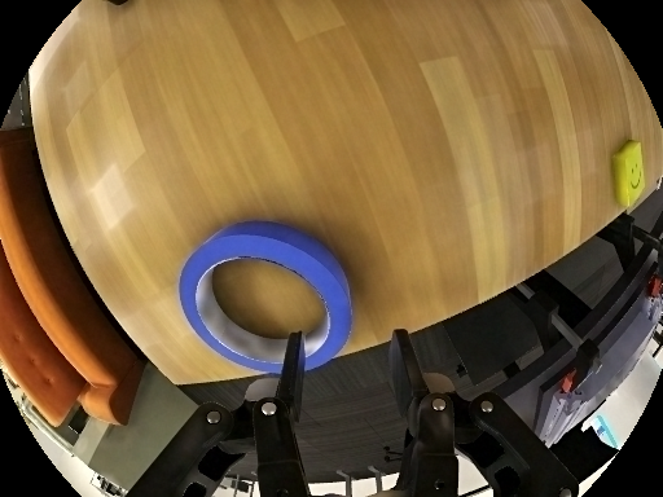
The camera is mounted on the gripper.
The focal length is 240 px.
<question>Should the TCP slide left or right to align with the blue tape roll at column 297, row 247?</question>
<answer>left</answer>
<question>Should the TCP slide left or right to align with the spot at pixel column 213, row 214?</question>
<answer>left</answer>
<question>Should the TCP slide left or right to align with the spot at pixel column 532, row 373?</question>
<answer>right</answer>
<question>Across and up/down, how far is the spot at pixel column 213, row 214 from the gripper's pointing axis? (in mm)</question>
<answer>left by 76 millimeters, then up by 54 millimeters</answer>
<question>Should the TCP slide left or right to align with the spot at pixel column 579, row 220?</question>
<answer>right</answer>
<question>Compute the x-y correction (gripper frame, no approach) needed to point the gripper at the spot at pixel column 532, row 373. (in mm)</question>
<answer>right by 234 millimeters, then down by 127 millimeters</answer>
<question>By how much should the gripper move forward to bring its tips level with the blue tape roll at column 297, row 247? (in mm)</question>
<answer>17 millimeters</answer>
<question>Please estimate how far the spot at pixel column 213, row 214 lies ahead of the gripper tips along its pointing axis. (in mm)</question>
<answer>40 millimeters</answer>
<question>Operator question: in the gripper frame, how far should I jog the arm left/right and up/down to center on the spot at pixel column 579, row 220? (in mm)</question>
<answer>right by 198 millimeters, then up by 58 millimeters</answer>
